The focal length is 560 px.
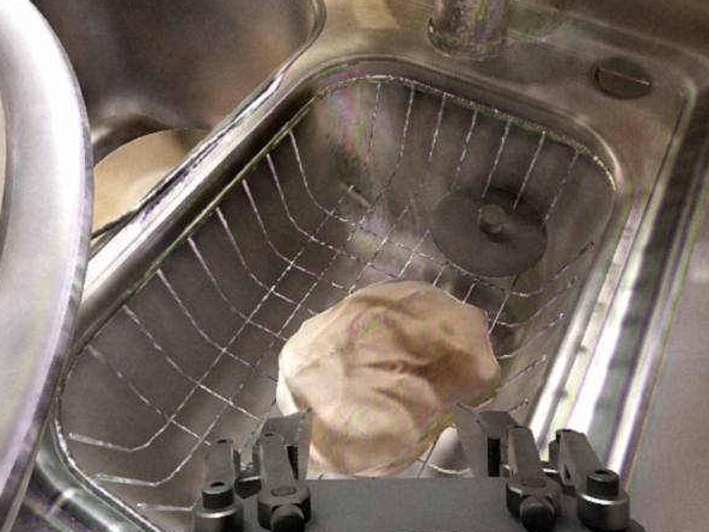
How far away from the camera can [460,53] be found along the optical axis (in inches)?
13.99

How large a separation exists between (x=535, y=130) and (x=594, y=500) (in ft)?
0.861

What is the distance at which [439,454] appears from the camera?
37.4 cm

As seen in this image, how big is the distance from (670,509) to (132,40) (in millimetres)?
588

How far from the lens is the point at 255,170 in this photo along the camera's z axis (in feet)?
1.099

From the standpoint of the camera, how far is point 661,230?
0.908ft

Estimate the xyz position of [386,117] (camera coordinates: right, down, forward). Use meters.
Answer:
(0.023, -0.105, 0.395)

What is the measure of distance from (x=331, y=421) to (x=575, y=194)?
0.204m

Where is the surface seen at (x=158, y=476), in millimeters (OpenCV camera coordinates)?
(-120, 129, 344)

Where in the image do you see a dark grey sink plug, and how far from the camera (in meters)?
[480, 243], 0.356 meters

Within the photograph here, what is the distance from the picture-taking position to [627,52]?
354 mm

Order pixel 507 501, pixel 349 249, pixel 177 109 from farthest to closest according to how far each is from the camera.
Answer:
pixel 177 109
pixel 349 249
pixel 507 501

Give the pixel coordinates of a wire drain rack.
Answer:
[182,237]

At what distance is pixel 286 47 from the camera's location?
464mm

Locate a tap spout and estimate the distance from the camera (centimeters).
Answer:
(462,31), 34.8 centimeters

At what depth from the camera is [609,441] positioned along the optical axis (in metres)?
0.215

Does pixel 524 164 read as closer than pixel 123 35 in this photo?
Yes

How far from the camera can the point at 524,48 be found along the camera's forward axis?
0.366 m

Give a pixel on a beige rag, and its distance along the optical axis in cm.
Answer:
(355, 361), 29.6 cm

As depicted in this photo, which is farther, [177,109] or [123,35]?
[177,109]

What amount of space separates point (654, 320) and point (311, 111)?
23.7cm
